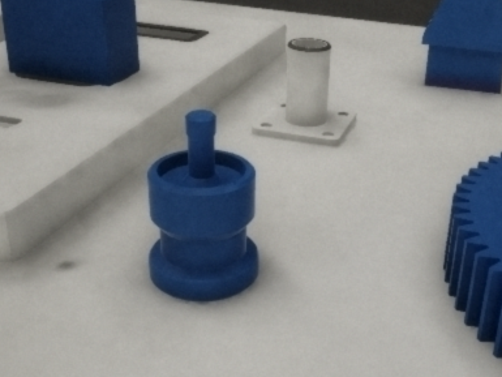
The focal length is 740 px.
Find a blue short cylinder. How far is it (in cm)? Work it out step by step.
Position in the image: (207, 185)
Edge pixels: (201, 109), (204, 301)
Size in the image = sqrt((204 - 201)^2 + (301 - 109)^2) = 192 px
Actual size: about 2.3 cm
Depth = focal length * actual size / size in the image = 740 * 2.3 / 192 = 8.9 cm
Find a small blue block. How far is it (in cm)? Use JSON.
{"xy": [466, 28], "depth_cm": 16.9}
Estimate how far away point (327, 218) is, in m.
0.114
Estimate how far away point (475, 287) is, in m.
0.088
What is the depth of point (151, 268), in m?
0.093
